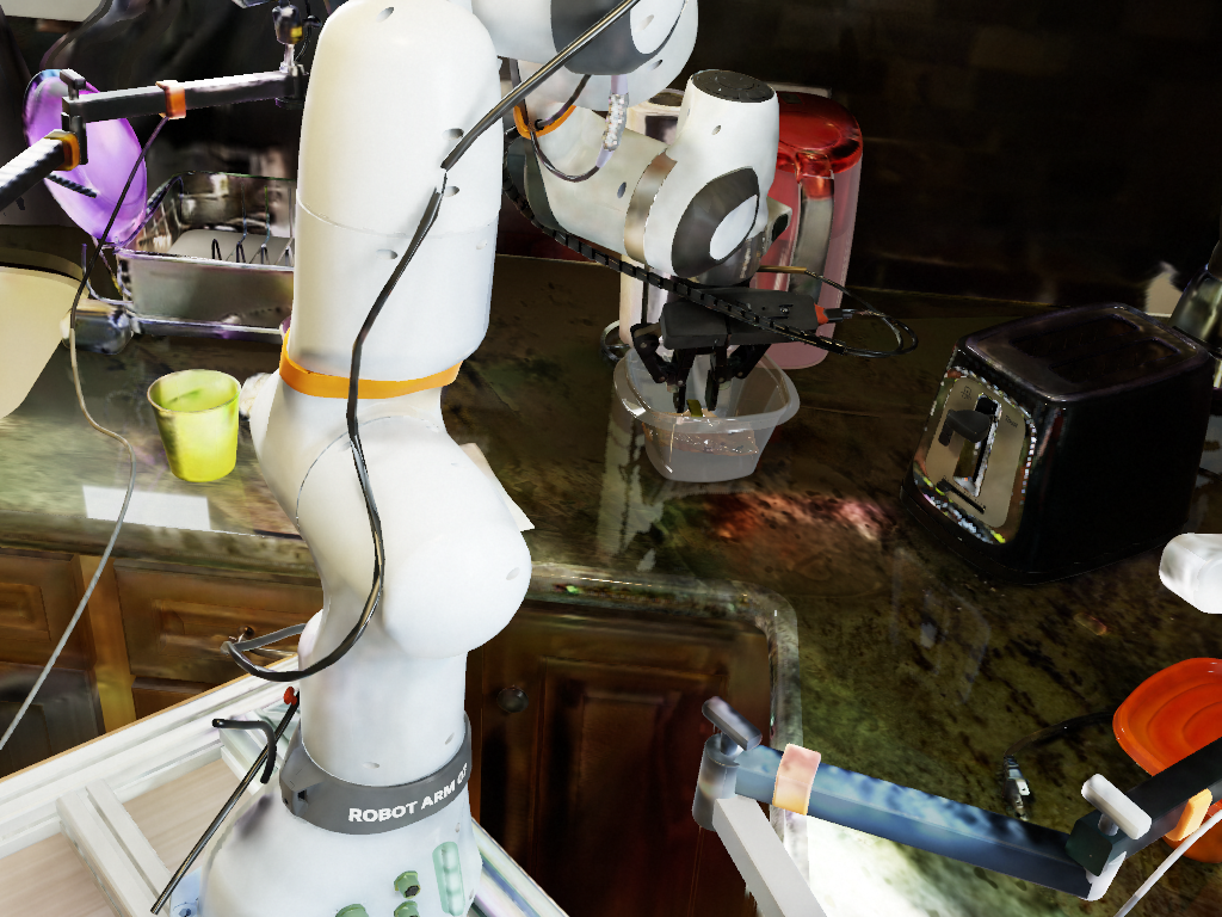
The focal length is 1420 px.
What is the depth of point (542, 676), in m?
1.345
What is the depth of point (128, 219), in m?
1.493
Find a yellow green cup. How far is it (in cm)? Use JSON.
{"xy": [195, 397], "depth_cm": 135.4}
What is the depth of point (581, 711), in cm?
136.1
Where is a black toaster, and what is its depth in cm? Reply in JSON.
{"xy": [1036, 502], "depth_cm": 123.4}
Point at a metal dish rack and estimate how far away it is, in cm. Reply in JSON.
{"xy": [229, 289], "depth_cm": 149.3}
